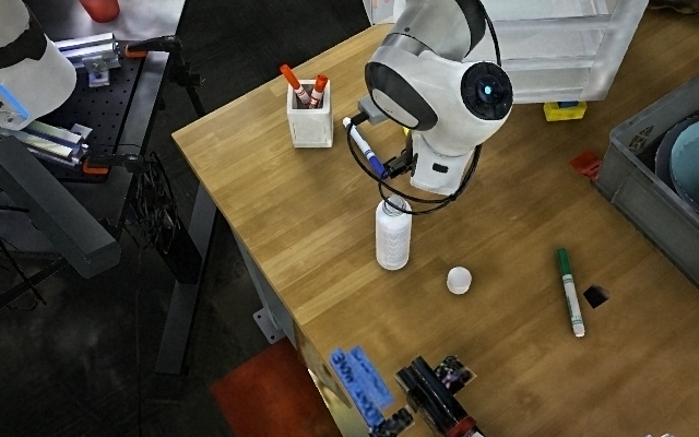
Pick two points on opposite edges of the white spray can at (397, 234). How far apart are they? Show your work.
Real size ≈ 4.9 cm
Opposite edges: (375, 234), (410, 234)
Size in pixels = 410 − 375 = 35 px
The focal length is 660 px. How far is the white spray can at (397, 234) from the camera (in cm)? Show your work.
Depth = focal length × real size / size in pixels = 660 × 4.9 / 35 = 92.4 cm
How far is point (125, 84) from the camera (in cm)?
118.5
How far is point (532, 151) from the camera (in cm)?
111.3
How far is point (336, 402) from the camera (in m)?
1.418
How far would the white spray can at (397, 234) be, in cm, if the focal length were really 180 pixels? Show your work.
Depth = focal length × real size / size in pixels = 180 × 4.9 / 35 = 25.2 cm
